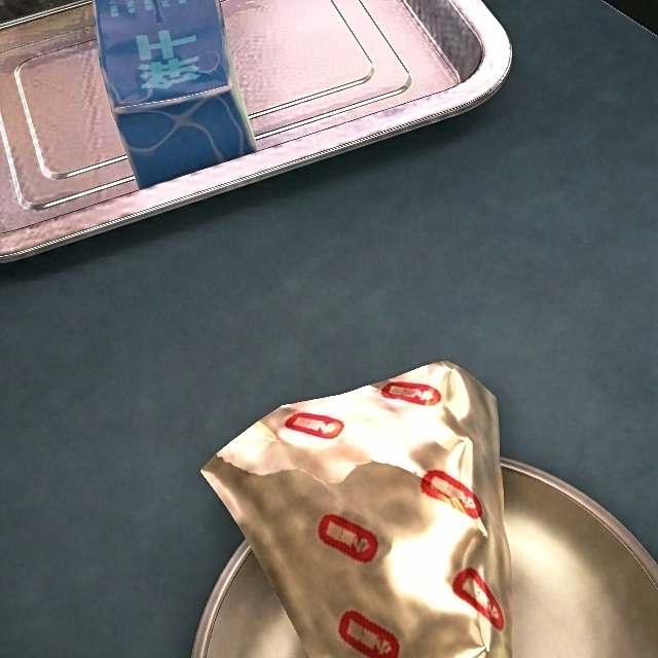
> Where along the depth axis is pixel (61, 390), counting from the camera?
Looking through the camera, pixel (61, 390) is about 327 mm away.
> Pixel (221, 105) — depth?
The camera sees pixel (221, 105) at a depth of 339 mm.
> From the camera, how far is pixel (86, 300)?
The depth of pixel (86, 300) is 349 mm.
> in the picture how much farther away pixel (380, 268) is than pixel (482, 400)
The depth gap between pixel (482, 400) and the farther pixel (380, 268) is 73 mm.
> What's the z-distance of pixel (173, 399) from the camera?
Looking through the camera, pixel (173, 399) is about 321 mm away.
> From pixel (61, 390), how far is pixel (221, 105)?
The distance separating pixel (61, 390) and pixel (221, 105) is roughly 117 mm.
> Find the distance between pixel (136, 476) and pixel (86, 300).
The 3D distance between pixel (136, 476) and pixel (86, 300) comes to 78 mm.
